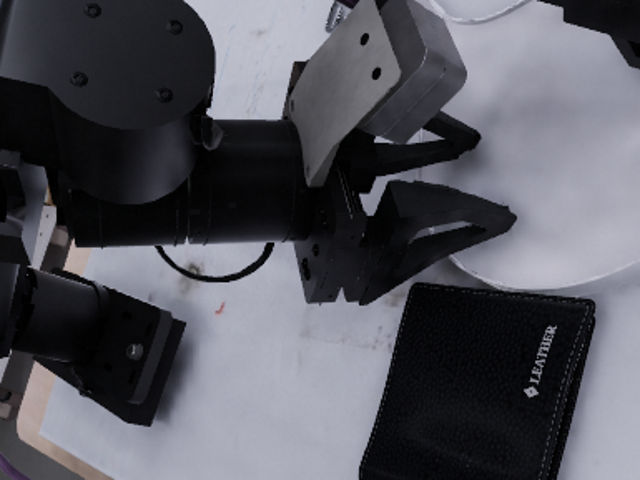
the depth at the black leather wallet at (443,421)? Roughly 346 millimeters from the viewpoint.
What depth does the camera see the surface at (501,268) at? Estimated at 356 millimeters.
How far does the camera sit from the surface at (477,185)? Close to 382 millimeters.
